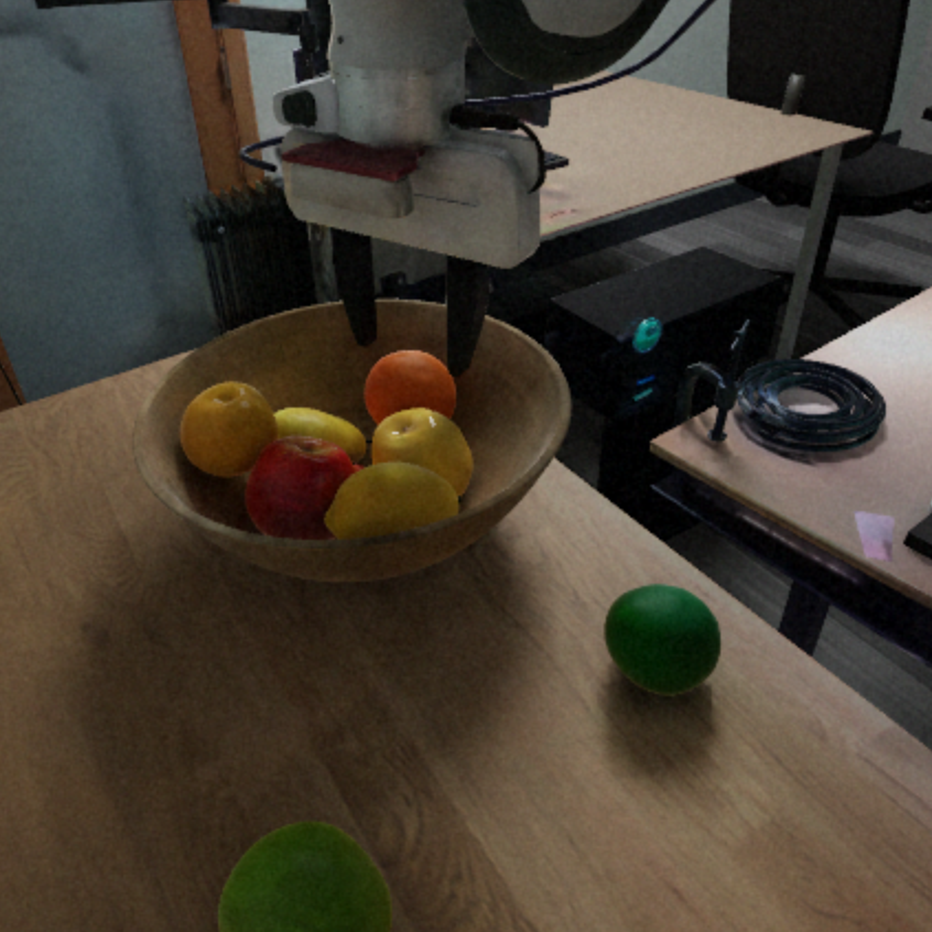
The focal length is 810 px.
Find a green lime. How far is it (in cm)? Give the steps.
Location: (675, 631)
Edge pixels: (625, 674), (700, 599)
Size in the image = sqrt((700 - 625)^2 + (674 - 599)^2) = 106 px
Actual size: about 6.3 cm
Distance from the camera = focal length * actual size / size in the image = 810 * 6.3 / 106 = 48.1 cm
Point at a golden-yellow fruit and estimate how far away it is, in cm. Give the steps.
Location: (239, 439)
Edge pixels: (194, 463), (261, 395)
Size in the image = sqrt((261 - 194)^2 + (463 - 395)^2) = 95 px
Actual size: about 7.1 cm
Distance from the camera = focal length * actual size / size in the image = 810 * 7.1 / 95 = 60.5 cm
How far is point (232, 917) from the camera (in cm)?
35.4
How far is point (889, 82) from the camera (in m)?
1.833
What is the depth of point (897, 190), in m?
2.060
